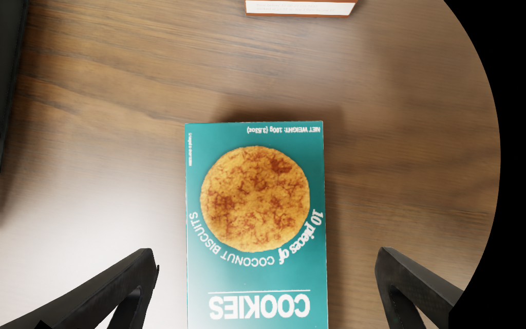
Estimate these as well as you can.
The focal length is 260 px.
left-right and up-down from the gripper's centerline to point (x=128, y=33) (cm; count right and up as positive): -10, +8
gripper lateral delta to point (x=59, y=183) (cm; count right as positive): -14
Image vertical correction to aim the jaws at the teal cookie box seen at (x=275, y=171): up
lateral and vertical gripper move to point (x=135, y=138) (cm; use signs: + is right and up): -9, +2
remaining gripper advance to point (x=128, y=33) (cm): 13
